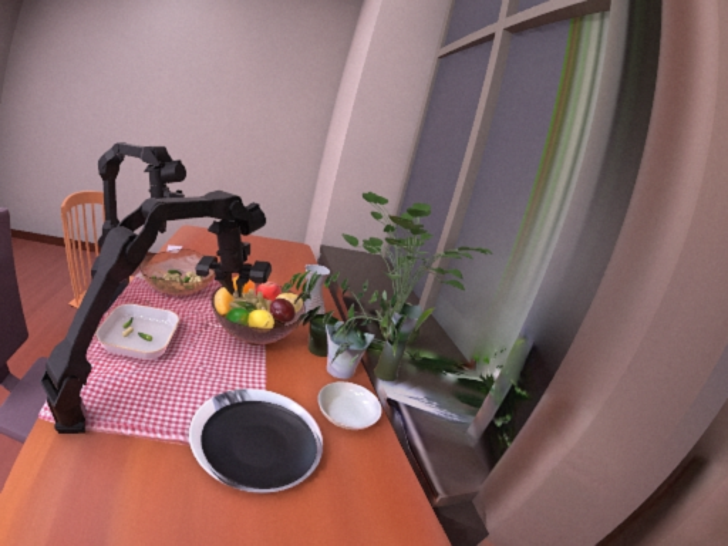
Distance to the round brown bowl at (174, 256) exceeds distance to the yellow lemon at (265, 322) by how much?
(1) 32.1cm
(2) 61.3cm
(1) 32.1cm
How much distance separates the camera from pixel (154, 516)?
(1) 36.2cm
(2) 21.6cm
(1) 36.2cm
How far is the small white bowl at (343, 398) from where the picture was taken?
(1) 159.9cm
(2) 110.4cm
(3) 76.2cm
(3) 76.2cm
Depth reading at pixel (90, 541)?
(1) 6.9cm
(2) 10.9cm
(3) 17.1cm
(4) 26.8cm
(4) 26.8cm
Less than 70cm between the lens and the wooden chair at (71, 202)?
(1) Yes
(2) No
(2) No
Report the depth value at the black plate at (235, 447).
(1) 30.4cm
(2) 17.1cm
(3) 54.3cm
(3) 54.3cm
